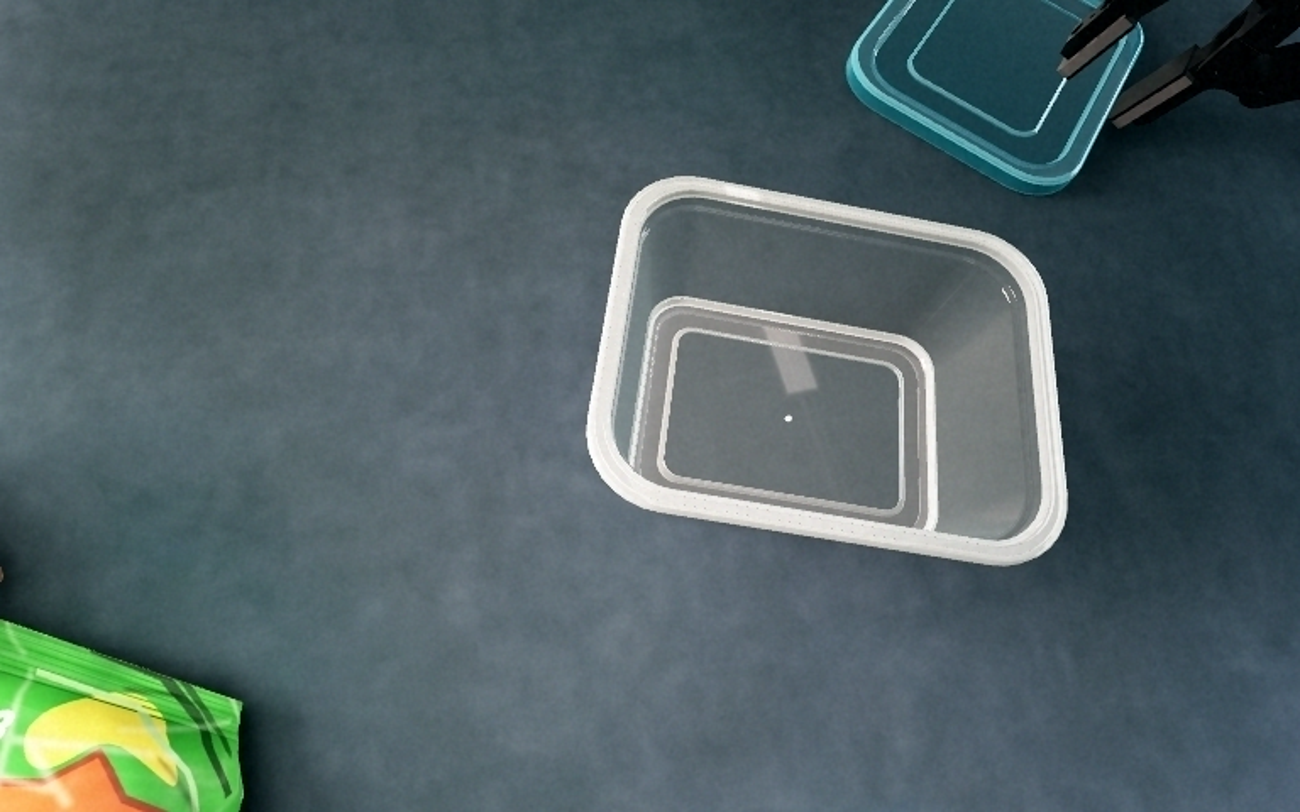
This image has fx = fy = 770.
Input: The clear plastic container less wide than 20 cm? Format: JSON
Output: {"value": true}
